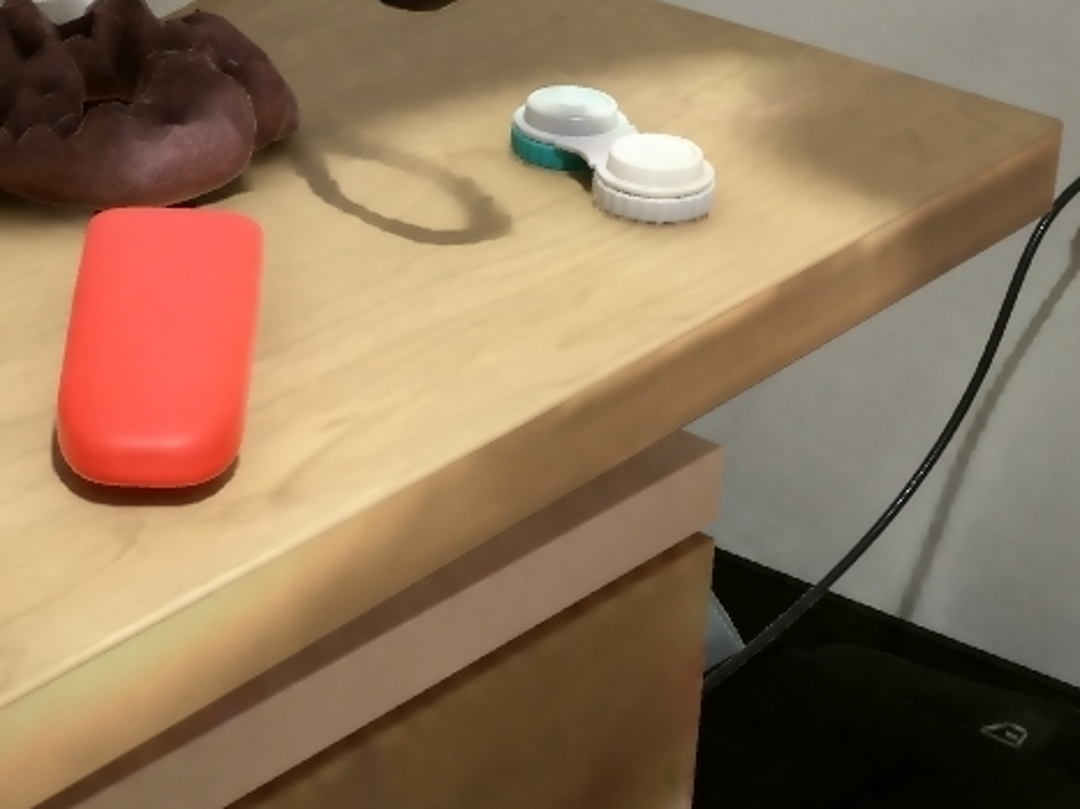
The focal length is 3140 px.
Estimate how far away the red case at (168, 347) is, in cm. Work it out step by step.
Actual size ≈ 4.0 cm
Edge pixels: (67, 334), (254, 359)
Size in pixels = sqrt((254 - 67)^2 + (359 - 334)^2) = 189 px
Depth = focal length * actual size / size in pixels = 3140 * 4.0 / 189 = 66.5 cm
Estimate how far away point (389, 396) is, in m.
0.703
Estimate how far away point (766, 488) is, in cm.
199.7
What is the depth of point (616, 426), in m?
0.734
